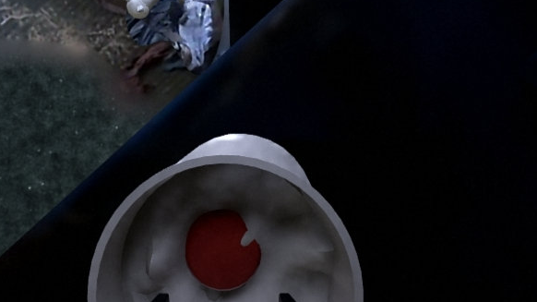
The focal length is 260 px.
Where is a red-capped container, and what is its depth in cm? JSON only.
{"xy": [213, 267], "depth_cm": 13.1}
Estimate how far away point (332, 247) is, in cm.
11.9
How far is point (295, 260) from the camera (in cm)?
12.8
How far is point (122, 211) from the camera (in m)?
0.108
